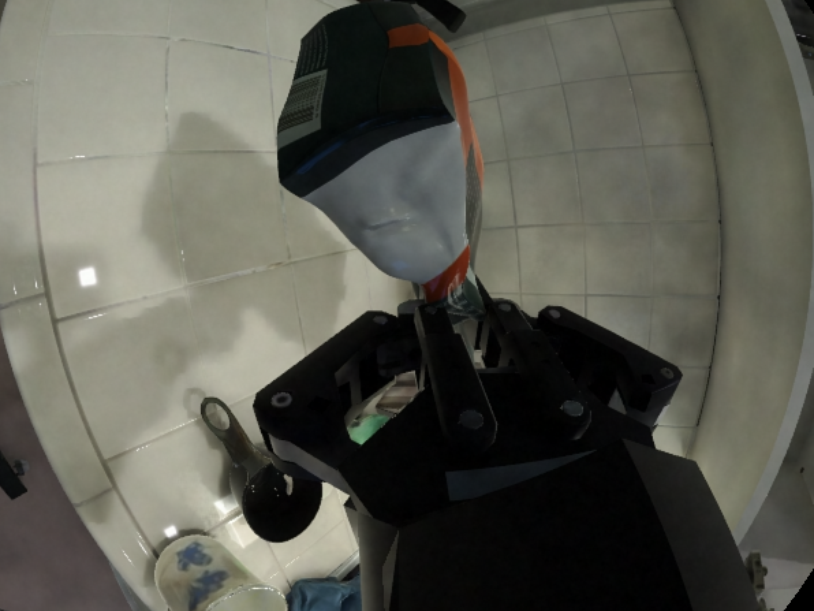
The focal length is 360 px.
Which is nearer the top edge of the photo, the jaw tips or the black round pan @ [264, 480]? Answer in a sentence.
The jaw tips are nearer the top of the photo than the black round pan @ [264, 480].
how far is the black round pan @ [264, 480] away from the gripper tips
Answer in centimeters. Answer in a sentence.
Distance is 27.4 cm.
